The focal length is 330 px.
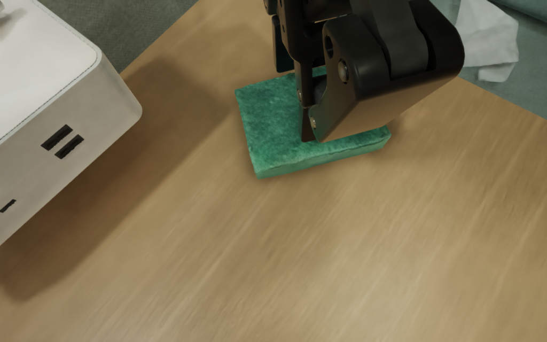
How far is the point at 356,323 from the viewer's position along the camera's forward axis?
0.171m

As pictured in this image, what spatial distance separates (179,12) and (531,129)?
34.7cm

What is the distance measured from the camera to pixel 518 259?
18.0 centimetres

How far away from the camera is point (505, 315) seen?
170mm

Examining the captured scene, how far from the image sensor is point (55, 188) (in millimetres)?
158

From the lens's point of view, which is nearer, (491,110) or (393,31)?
(393,31)

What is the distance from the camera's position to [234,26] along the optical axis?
0.252 metres

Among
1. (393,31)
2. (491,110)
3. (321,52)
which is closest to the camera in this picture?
(393,31)

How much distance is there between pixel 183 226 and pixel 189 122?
0.070 meters

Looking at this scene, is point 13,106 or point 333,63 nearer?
point 333,63

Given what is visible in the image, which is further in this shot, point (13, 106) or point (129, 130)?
point (129, 130)

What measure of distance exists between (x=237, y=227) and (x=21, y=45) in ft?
0.435

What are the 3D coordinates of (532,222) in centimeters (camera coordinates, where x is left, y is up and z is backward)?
(-14.6, -2.9, -18.8)

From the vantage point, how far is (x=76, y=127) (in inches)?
5.77

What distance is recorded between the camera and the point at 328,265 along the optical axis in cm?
18.3

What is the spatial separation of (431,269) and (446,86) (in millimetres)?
123

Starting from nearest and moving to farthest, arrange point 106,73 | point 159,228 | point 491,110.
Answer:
point 106,73 → point 159,228 → point 491,110

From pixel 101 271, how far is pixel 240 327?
8.4cm

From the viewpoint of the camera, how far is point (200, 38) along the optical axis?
248mm

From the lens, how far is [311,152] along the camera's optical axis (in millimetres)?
192

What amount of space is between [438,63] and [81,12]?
31.1 centimetres

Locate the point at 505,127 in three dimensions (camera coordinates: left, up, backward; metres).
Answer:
(-0.147, 0.028, -0.211)

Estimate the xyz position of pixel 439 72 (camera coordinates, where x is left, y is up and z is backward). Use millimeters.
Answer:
(-39, 23, -77)
